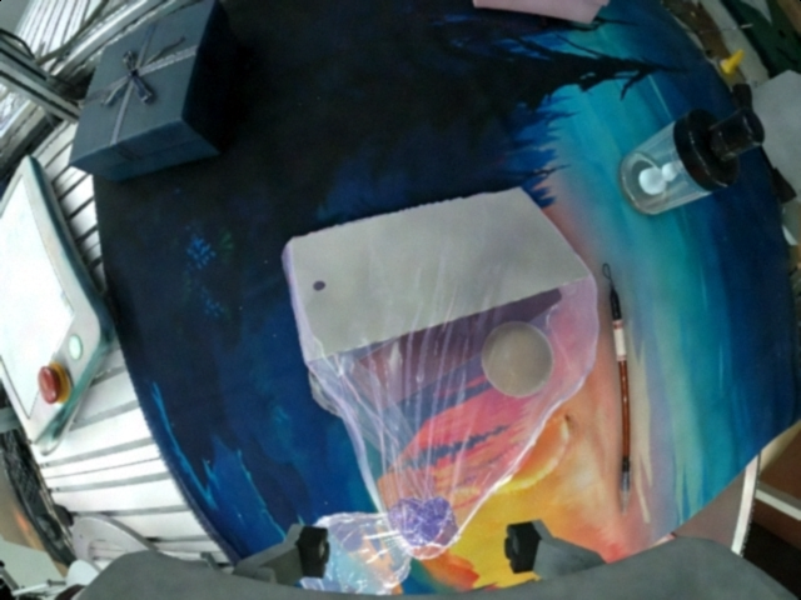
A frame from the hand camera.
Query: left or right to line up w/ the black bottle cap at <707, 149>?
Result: Right
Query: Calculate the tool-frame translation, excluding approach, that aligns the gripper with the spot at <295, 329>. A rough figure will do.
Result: 0.09 m to the left / 0.08 m up
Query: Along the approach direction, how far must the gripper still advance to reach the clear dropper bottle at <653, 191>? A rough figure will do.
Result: 0.10 m
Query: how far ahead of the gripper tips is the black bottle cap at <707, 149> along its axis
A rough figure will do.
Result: 0.03 m
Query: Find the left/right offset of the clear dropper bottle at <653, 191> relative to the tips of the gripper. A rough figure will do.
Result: 0.21 m to the right
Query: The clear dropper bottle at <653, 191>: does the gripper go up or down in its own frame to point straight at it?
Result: Up
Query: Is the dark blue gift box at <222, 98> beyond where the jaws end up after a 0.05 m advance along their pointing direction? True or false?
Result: True
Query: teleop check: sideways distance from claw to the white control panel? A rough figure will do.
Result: 0.36 m to the left
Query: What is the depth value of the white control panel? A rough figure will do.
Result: 0.23 m
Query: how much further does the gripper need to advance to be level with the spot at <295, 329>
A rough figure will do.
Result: 0.14 m
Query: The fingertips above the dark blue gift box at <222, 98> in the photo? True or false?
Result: False
